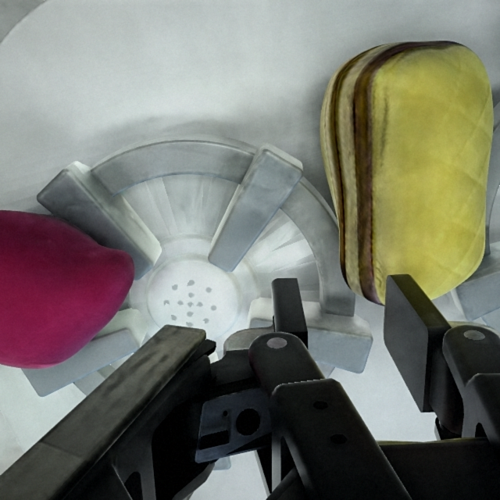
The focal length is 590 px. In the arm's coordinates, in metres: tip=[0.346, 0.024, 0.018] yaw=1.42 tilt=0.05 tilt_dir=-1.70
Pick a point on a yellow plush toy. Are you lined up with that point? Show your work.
Yellow plush toy: pixel (380, 109)
Spot straight below the gripper: (321, 239)
Offset right in the image ≈ 0.013 m
Offset up in the image ≈ 0.053 m
Image right, in the arm's axes = (cos(yaw), sin(yaw)) = (cos(1.42), sin(1.42)) = (0.150, 0.989)
Image up, in the arm's axes = (-sin(yaw), cos(yaw)) = (-0.989, 0.150)
Move = offset right × image right + offset up × image up = 0.013 × (0.150, 0.989) + 0.053 × (-0.989, 0.150) = (-0.050, 0.021) m
Goal = tip + move = (0.346, 0.024) + (-0.050, 0.021) = (0.296, 0.045) m
Distance to move = √((-0.050)² + 0.021²) = 0.054 m
Lined up (within 0.02 m)? 0.054 ≥ 0.02, so no
